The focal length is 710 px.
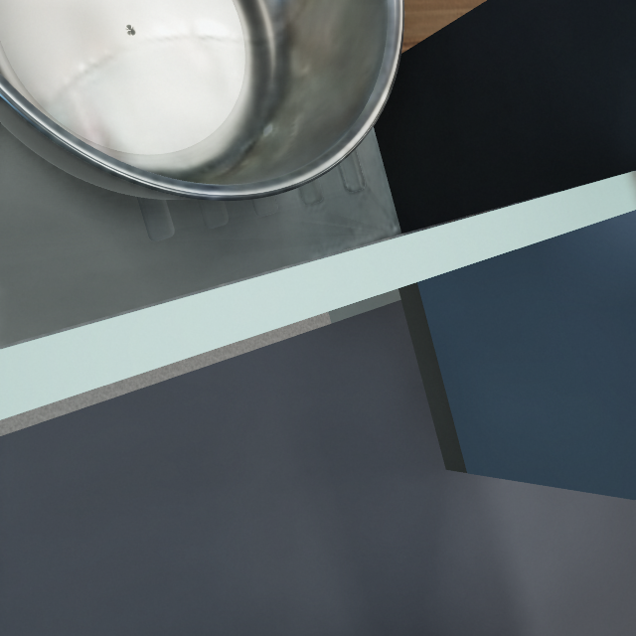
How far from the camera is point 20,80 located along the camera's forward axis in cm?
18.4

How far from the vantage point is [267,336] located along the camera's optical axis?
83.2 cm

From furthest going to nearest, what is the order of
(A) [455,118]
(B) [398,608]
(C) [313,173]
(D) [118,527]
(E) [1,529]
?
(B) [398,608], (D) [118,527], (E) [1,529], (A) [455,118], (C) [313,173]

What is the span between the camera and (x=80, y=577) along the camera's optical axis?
70.5cm

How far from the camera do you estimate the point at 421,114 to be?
8.84 inches

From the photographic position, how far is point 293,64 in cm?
21.9

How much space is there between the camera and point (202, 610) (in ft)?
2.518

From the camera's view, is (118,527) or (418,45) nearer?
(418,45)

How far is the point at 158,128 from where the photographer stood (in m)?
0.203

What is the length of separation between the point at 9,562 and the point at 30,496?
0.205ft

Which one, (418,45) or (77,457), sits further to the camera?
(77,457)

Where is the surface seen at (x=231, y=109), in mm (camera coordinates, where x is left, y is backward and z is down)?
(26, -215, -63)

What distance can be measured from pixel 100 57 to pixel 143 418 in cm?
59.4

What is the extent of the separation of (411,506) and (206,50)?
798mm

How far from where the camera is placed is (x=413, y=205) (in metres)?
0.239

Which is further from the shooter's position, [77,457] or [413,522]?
[413,522]

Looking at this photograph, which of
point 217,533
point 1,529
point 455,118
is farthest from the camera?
point 217,533

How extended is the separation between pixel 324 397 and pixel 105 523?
0.945 ft

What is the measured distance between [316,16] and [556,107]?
7.7 cm

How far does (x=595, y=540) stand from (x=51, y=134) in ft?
3.767

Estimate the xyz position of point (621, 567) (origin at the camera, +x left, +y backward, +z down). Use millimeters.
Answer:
(-483, -1136, 398)

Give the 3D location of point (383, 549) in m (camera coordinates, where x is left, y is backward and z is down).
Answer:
(-0.082, -0.897, 0.291)

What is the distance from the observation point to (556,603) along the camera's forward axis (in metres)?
1.053
